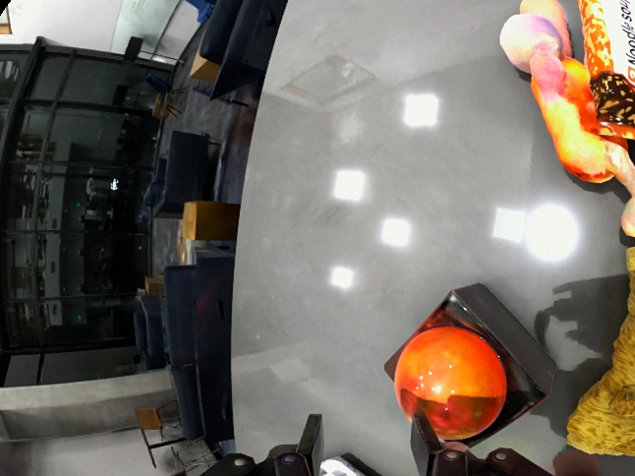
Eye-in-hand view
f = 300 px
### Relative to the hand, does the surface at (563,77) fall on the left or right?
right

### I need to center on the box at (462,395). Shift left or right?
right

